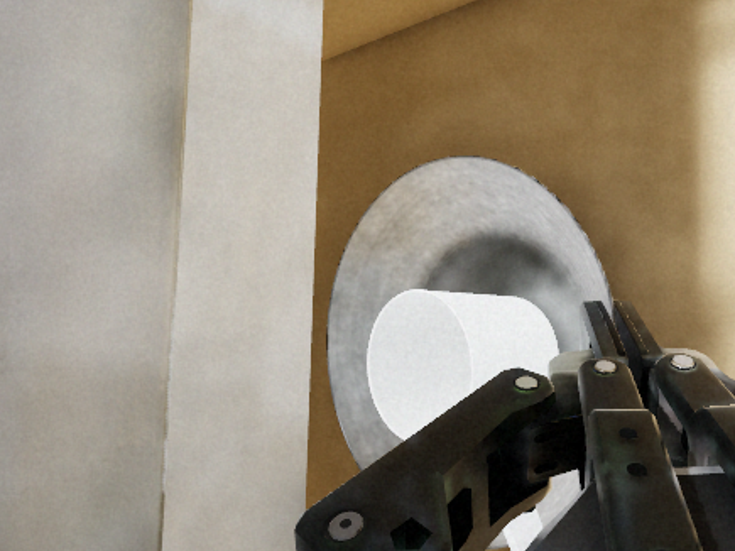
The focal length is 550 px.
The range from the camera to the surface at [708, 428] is 8.4 centimetres.
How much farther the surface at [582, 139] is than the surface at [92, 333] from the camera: 14.8 centimetres.
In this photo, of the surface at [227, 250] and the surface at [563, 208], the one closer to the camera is the surface at [227, 250].
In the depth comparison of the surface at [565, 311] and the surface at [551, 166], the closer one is the surface at [565, 311].
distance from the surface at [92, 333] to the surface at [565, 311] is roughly 15.9 centimetres
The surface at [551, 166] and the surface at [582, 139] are 1.7 centimetres apart.
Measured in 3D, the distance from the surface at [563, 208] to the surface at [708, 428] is 8.5 centimetres.
